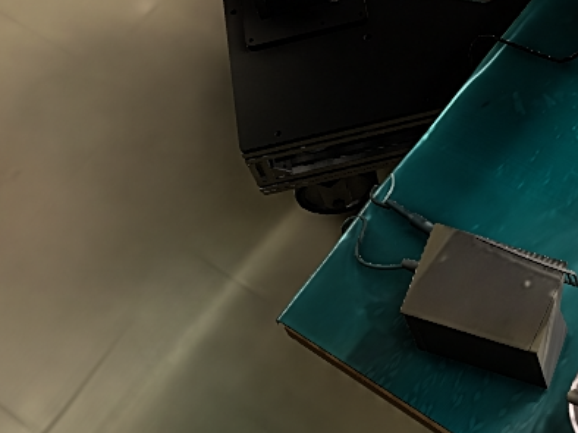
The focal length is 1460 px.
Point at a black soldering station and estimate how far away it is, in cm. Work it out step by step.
Pixel: (484, 311)
Edge pixels: (412, 281), (567, 328)
Size in pixels = sqrt((567 - 412)^2 + (328 - 281)^2) = 162 px
Actual size: about 16.8 cm
Distance from the camera = focal length * actual size / size in pixels = 1460 * 16.8 / 162 = 151.4 cm
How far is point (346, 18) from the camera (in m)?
2.209
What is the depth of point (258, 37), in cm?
222.6
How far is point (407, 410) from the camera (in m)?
1.520
